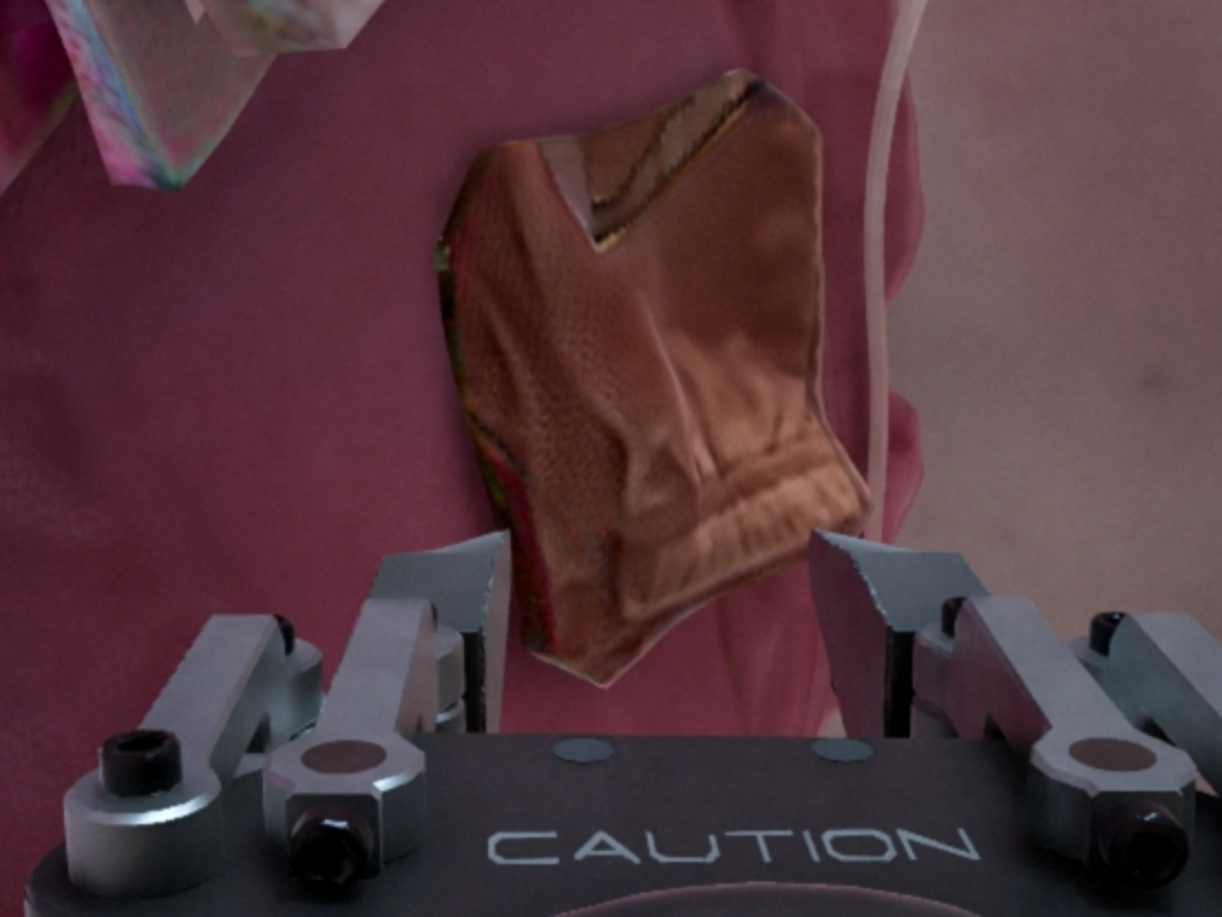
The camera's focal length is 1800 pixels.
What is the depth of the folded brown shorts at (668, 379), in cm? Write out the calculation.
True size ≈ 12.1 cm
Opposite edges: (603, 124), (724, 594)
Size in pixels = √((724 − 603)² + (594 − 124)²) = 485 px
Depth = focal length × true size ÷ size in pixels = 1800 × 12.1 ÷ 485 = 44.9 cm
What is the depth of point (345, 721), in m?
0.128
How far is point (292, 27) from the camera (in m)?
0.166
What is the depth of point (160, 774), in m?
0.115
